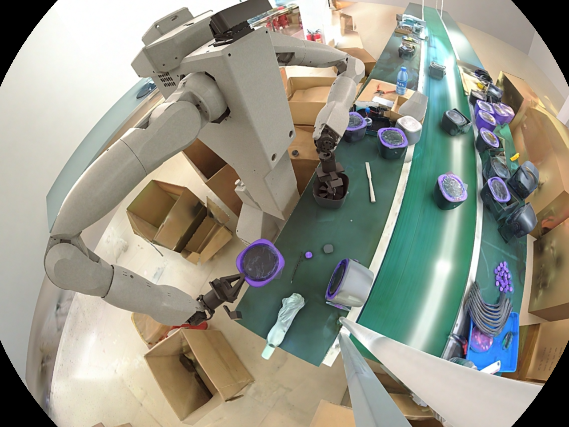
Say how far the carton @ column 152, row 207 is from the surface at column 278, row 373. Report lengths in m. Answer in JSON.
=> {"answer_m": 1.812}
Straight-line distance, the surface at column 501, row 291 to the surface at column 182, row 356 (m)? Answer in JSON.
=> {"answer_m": 2.103}
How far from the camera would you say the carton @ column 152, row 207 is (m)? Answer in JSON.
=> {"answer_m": 1.802}
